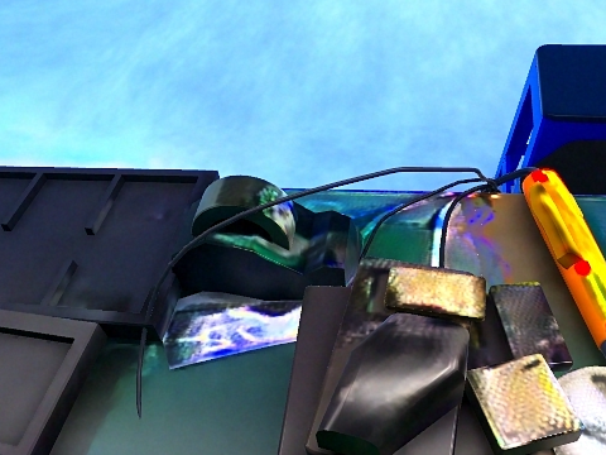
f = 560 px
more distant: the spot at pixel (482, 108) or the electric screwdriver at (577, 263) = spot at pixel (482, 108)
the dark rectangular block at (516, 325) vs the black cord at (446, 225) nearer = dark rectangular block
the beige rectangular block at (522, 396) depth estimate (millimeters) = 298
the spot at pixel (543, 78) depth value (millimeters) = 1170
